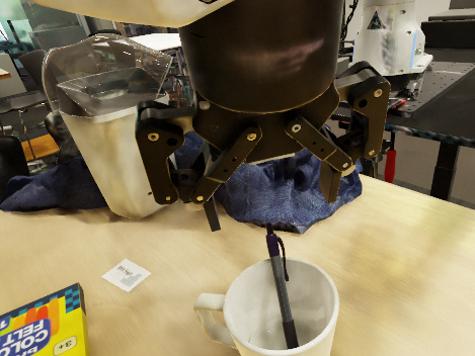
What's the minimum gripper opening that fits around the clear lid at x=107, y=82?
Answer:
The clear lid at x=107, y=82 is approximately 0.104 m in width.
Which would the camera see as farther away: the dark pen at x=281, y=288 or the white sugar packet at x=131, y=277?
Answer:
Comparing the dark pen at x=281, y=288 with the white sugar packet at x=131, y=277, the object at greater depth is the white sugar packet.
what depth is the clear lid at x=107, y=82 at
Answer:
The z-distance from the camera to the clear lid at x=107, y=82 is 0.431 m.
